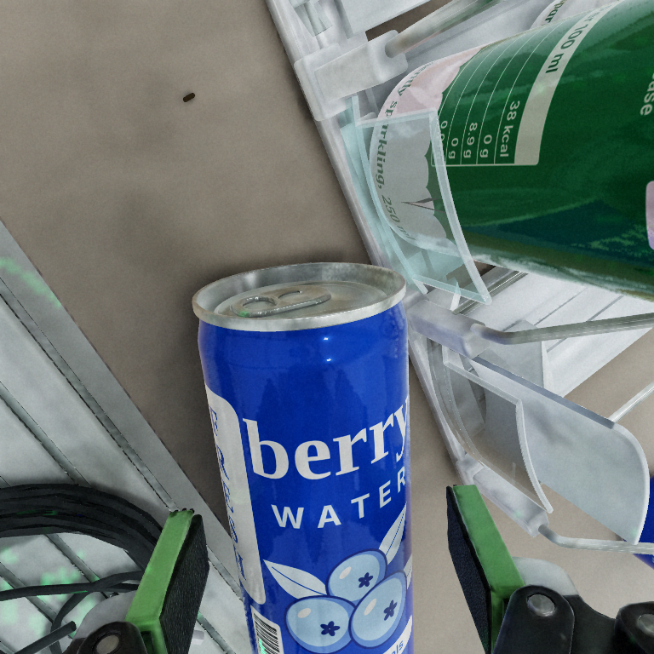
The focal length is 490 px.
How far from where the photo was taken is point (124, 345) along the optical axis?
0.434 ft

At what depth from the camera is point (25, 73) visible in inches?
4.23

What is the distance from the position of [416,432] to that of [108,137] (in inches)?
5.48

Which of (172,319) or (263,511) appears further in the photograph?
(172,319)

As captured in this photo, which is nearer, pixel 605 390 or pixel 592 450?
pixel 592 450

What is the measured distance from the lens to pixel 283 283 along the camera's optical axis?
139 millimetres

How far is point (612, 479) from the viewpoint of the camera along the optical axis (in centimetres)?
13.6

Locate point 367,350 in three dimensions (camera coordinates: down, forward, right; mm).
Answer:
(5, 102, 8)

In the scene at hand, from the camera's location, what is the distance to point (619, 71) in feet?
0.23

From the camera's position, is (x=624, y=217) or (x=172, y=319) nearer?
(x=624, y=217)

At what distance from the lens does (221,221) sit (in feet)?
0.44

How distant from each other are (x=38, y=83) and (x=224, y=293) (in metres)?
0.06

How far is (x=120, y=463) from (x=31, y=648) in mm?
92

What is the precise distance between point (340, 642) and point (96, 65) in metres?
0.15

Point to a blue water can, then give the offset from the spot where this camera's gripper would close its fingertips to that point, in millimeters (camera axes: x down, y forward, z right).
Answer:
[301, 432], offset (-34, -47, -5)

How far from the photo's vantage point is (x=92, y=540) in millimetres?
291

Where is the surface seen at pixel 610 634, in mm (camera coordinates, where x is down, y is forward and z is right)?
(60, 95, 55)

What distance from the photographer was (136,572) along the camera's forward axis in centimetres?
30.2
